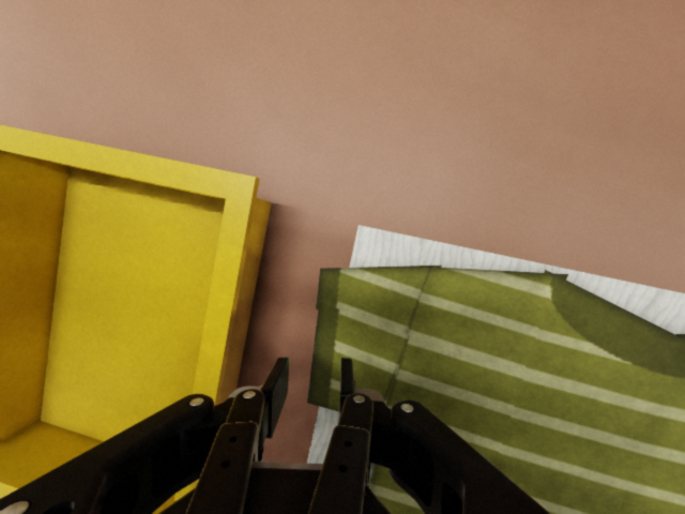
**Need the camera-distance difference: the point at column 27, row 153 minus the board at column 370, row 248.**
Roughly 6.0 centimeters

**I'd like the distance from the camera to the point at column 79, row 396.**
Roughly 34.2 centimeters

**the depth at the point at column 47, row 354?**
Roughly 34.3 centimeters

**Estimate the distance between the camera and the point at column 278, row 227.**
Roughly 29.9 centimeters

**How distant is the board at column 370, row 248 from the point at column 563, row 64?**
Roughly 26.2 centimeters

